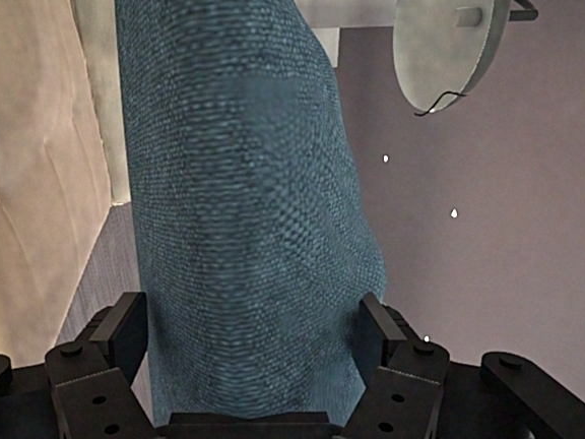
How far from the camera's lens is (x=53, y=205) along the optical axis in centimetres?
64.3

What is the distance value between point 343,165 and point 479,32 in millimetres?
1003

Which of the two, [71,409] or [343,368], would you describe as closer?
[71,409]

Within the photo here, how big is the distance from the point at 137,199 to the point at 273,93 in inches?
2.50

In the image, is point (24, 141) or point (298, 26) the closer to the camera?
point (298, 26)

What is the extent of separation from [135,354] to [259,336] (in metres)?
0.05

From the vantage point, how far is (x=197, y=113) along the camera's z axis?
9.3cm

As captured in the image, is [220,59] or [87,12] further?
[87,12]

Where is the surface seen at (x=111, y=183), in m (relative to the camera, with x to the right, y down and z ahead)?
(-0.483, -0.096, 1.106)

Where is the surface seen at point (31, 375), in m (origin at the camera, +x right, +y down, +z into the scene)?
(-0.062, 0.037, 0.098)

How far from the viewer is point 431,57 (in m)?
1.11

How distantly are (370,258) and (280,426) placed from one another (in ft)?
0.25

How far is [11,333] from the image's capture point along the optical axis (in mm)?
467

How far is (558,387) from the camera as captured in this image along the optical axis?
96 millimetres

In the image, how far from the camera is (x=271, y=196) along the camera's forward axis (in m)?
0.10

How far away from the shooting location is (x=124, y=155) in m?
1.08

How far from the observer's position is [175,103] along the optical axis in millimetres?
96

